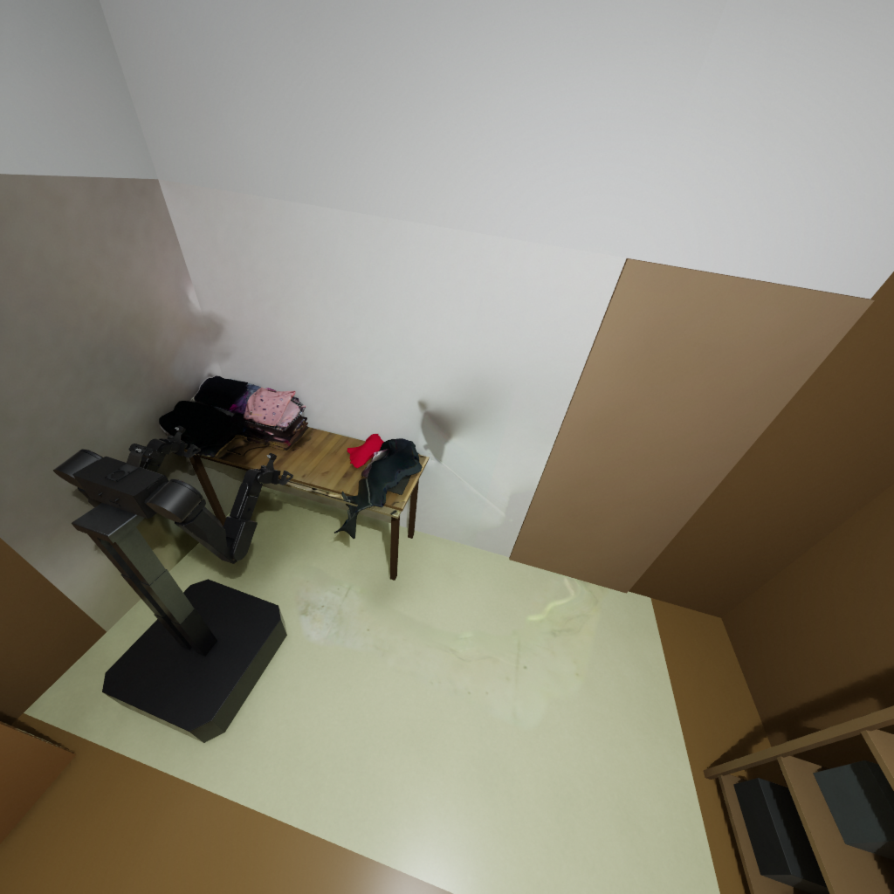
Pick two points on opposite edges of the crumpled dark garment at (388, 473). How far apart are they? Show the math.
True span ~ 39.7 cm
Opposite edges: (370, 493), (415, 447)
Apparent span = sqrt((415 - 370)**2 + (493 - 447)**2) = 64 px
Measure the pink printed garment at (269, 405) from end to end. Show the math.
True span ~ 25.7 cm
Opposite edges: (247, 400), (285, 409)
Apparent span = sqrt((285 - 247)**2 + (409 - 400)**2) = 39 px
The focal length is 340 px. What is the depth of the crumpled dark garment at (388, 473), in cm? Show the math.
Depth = focal length * true span / apparent span = 340 * 39.7 / 64 = 210.9 cm
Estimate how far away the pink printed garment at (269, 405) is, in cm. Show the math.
Depth = focal length * true span / apparent span = 340 * 25.7 / 39 = 224.1 cm
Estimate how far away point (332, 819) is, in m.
1.529
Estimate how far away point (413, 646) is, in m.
2.123
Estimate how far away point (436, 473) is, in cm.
238.5
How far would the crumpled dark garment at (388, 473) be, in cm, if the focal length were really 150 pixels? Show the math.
Depth = focal length * true span / apparent span = 150 * 39.7 / 64 = 93.0 cm
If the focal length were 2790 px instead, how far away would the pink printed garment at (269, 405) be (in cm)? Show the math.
Depth = focal length * true span / apparent span = 2790 * 25.7 / 39 = 1838.5 cm
